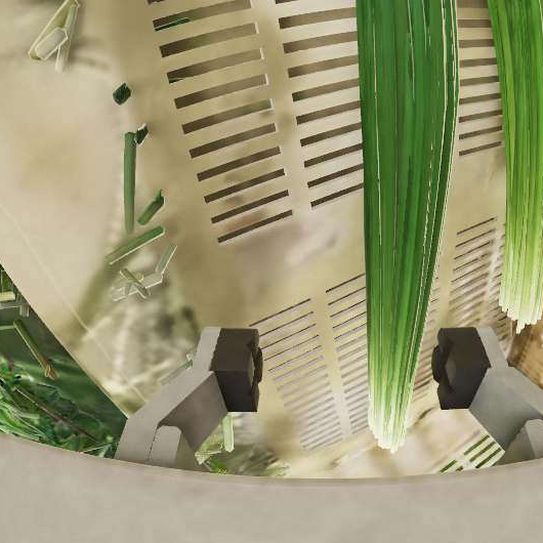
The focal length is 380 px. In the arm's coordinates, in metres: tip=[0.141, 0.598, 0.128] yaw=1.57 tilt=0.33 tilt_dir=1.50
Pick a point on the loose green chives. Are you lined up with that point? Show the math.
Loose green chives: at (35, 423)
Going straight down, the gripper lands at: (277, 206)
Error right in the image ≈ -0.199 m
Error up in the image ≈ -0.131 m
Image right, in the arm's axes = (cos(yaw), sin(yaw)) = (cos(1.57), sin(1.57)) = (0.001, 1.000)
Image up, in the arm's axes = (-sin(yaw), cos(yaw)) = (-1.000, 0.001)
Move = error right * image right + error up * image up = -0.199 * (0.001, 1.000) + (-0.131) * (-1.000, 0.001) = (0.131, -0.199) m
Target = tip + move = (0.141, 0.598) + (0.131, -0.199) = (0.272, 0.399) m
Length of the move = sqrt(0.131^2 + (-0.199)^2) = 0.238 m
Lined up (within 0.02 m)? 0.238 >= 0.02, so no
